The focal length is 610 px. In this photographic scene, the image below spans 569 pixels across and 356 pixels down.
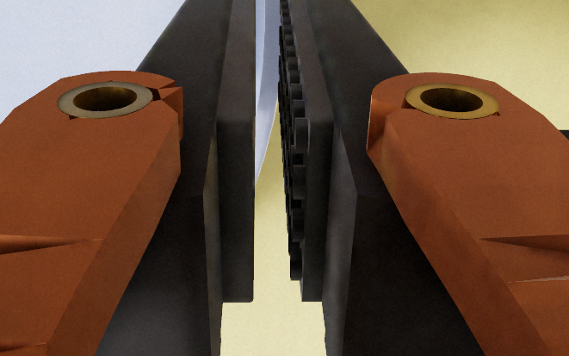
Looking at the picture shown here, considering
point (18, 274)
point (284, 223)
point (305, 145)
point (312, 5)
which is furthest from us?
point (284, 223)

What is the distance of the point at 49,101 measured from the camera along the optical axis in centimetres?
3.8

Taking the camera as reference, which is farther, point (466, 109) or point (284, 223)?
point (284, 223)

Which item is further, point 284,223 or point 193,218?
point 284,223

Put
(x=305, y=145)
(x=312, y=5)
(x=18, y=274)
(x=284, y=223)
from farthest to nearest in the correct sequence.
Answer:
1. (x=284, y=223)
2. (x=312, y=5)
3. (x=305, y=145)
4. (x=18, y=274)

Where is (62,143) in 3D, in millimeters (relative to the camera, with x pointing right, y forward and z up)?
(-12, 33, 2)

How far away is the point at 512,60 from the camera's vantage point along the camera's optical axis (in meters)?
0.20

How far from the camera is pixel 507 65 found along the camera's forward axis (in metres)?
0.20

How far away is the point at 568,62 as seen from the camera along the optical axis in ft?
0.63

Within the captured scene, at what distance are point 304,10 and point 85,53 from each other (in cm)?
7.7

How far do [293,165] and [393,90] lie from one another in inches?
0.66

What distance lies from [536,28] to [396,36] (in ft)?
0.14

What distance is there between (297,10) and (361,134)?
0.124 feet

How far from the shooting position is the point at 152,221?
0.107 ft

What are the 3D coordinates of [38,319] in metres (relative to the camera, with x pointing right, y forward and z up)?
(-0.009, 0.022, -0.005)

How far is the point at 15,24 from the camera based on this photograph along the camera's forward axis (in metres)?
0.14

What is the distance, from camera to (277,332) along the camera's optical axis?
253mm

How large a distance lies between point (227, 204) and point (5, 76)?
11.4 centimetres

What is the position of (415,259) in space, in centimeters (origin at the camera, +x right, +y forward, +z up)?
(0.9, 4.0, -0.5)

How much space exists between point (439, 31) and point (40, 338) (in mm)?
193

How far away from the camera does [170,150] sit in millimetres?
36

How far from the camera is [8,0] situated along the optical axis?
0.445 ft

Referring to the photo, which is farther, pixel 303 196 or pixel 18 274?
pixel 303 196
